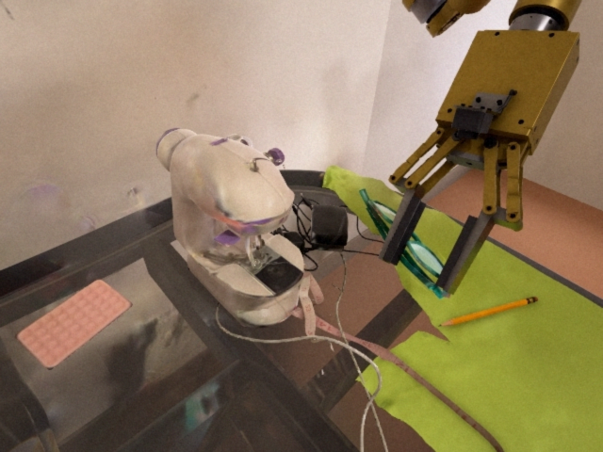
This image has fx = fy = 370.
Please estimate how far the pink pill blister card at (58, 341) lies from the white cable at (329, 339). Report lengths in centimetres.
about 29.6 centimeters
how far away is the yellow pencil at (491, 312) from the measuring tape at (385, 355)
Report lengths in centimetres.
about 15.0 centimeters
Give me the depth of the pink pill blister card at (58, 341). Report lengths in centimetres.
about 39.3 centimeters
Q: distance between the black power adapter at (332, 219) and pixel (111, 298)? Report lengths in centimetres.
about 30.0 centimeters
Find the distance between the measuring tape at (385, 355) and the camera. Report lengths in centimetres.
about 39.4 centimeters
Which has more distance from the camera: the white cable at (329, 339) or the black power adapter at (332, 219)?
the black power adapter
